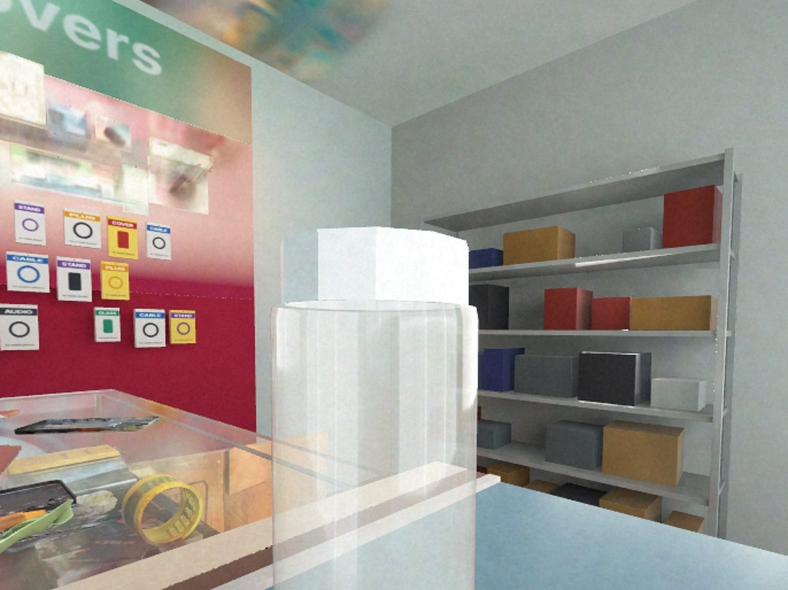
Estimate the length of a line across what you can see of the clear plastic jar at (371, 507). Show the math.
Physical size ~ 6.0 cm
Edges: (272, 507), (475, 507)
Size in pixels = 475 - 272 = 203 px
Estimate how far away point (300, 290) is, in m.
0.122
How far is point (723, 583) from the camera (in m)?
0.226
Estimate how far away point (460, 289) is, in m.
0.129
